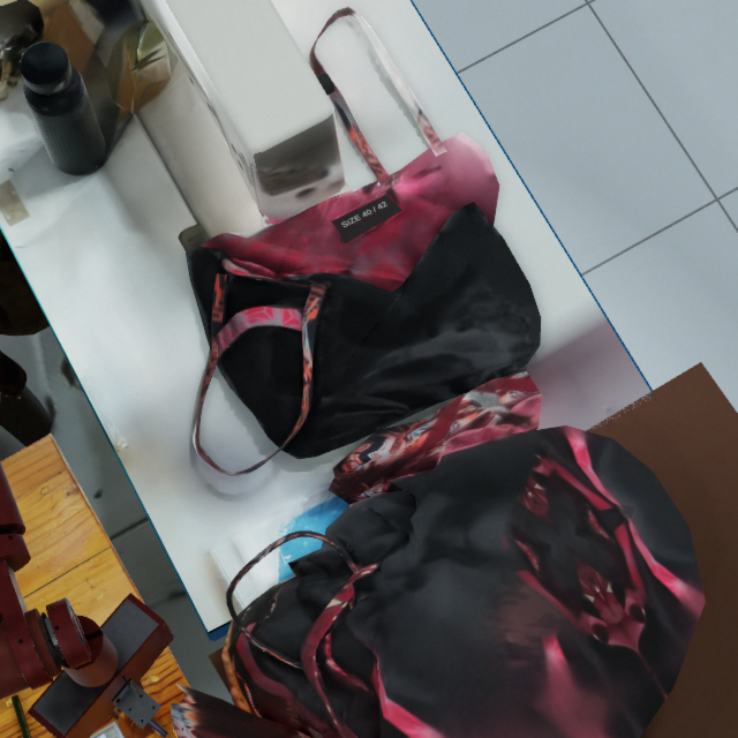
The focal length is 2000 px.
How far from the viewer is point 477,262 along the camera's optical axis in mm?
2280

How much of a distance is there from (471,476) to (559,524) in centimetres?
10.5

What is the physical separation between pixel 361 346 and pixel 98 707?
0.568 m

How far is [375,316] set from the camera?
2.240m

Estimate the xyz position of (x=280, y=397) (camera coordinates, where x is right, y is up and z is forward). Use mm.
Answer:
(-97, -31, 2209)

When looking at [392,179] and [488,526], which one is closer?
[488,526]

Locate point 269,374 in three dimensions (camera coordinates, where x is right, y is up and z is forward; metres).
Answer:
(-0.110, -0.006, 2.215)

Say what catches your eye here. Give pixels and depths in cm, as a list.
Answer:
- black bottle (76, 140): 227.5 cm

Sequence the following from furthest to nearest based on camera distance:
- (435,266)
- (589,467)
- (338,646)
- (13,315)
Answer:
1. (13,315)
2. (435,266)
3. (589,467)
4. (338,646)

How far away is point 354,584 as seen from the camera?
198.9 centimetres

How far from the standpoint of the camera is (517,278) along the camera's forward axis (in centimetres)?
228.1

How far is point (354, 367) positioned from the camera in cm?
221.4

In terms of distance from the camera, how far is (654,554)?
6.784 feet

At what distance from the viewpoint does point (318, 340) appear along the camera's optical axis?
7.290ft

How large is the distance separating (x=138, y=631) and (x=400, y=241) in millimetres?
665

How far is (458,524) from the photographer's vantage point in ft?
6.621

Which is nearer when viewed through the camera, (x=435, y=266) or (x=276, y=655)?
(x=276, y=655)

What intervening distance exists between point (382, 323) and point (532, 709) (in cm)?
49.1
